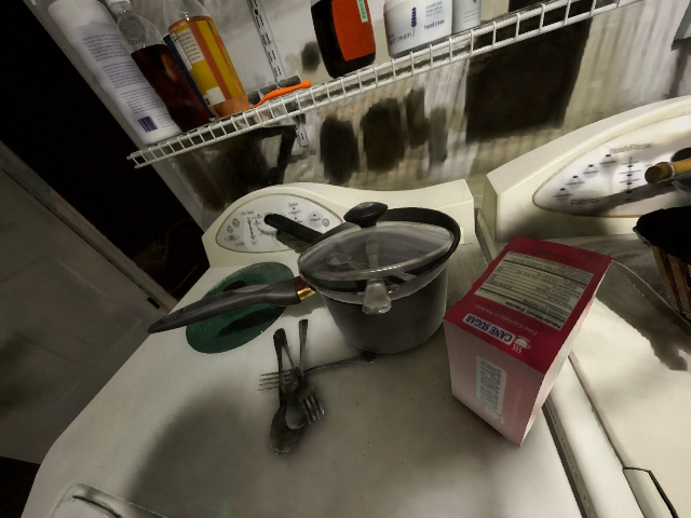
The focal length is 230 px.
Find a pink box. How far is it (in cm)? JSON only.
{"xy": [500, 328], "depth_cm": 16.4}
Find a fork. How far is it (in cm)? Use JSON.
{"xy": [366, 354], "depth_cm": 33.5}
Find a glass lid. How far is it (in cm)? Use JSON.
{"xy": [393, 242], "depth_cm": 23.6}
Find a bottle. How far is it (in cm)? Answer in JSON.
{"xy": [207, 70], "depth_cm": 36.5}
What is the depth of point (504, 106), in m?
0.596
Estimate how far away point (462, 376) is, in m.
0.221
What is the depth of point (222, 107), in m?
0.394
